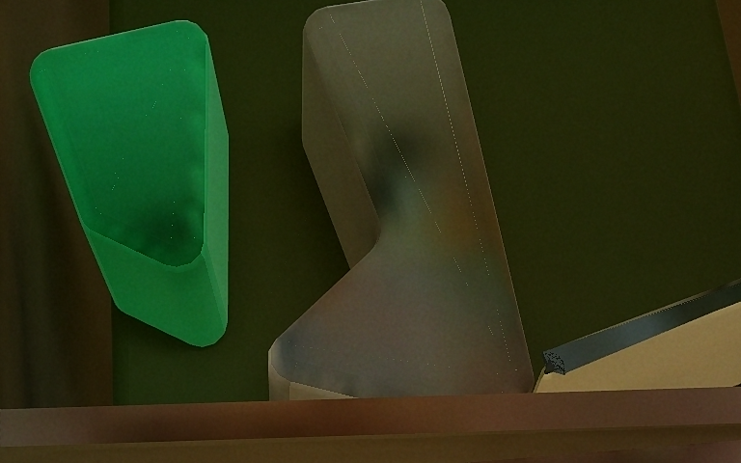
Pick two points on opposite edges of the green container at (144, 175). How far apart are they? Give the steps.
Real size ≈ 6.0 cm
Opposite edges: (113, 34), (181, 340)
Apparent size = √((181 − 113)² + (340 − 34)²) = 313 px
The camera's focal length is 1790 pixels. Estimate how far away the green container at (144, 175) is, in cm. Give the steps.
Depth = focal length × real size ÷ apparent size = 1790 × 6.0 ÷ 313 = 34.3 cm
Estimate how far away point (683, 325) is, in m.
0.289
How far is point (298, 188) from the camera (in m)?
0.362
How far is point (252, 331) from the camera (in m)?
0.349
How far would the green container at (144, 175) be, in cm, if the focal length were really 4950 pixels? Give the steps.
Depth = focal length × real size ÷ apparent size = 4950 × 6.0 ÷ 313 = 94.9 cm
